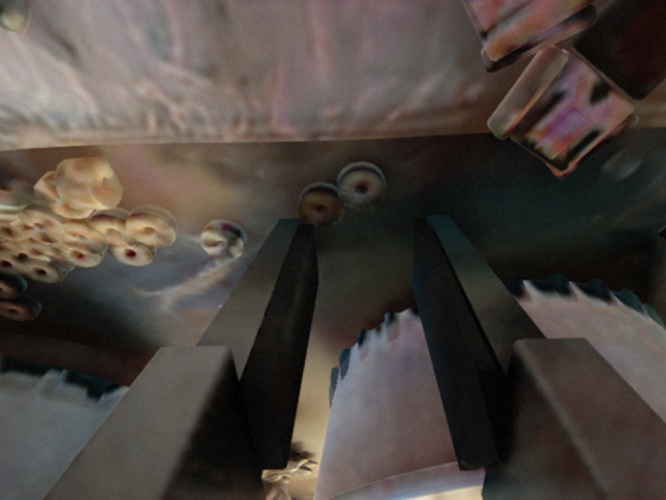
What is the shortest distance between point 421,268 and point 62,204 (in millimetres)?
69

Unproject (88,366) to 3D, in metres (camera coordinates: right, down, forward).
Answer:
(-0.071, 0.034, 0.110)

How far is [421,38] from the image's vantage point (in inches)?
1.88

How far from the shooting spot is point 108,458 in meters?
0.025

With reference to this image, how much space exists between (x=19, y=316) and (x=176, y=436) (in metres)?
0.104

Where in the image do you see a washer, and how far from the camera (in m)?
(312,194), 0.070 m

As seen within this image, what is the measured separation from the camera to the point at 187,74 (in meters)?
0.053

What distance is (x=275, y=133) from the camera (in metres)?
0.058

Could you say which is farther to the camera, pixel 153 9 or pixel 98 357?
pixel 98 357

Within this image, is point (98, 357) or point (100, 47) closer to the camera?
point (100, 47)

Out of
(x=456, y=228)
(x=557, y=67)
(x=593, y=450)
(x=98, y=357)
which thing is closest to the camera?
(x=593, y=450)

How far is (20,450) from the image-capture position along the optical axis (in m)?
0.081

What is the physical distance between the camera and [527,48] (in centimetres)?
4.1

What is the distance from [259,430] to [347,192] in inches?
1.75

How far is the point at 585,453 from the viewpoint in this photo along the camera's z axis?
0.073 ft

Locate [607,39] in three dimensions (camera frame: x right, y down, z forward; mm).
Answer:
(32, -25, 40)

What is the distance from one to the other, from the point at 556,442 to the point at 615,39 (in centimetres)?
4.4

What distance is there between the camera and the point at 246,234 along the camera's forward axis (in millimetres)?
82
